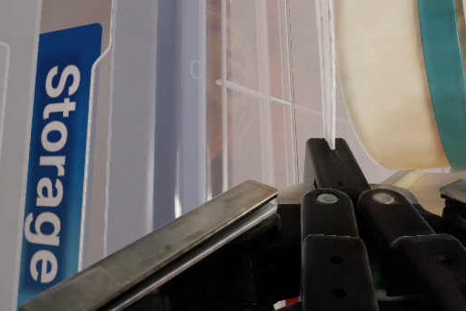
The axial distance from the jaws to the cream cylinder at pixel x=412, y=3 is 66 mm.
The side offset from the fingertips to the cream cylinder at pixel x=412, y=3 works out to 45 mm to the right.
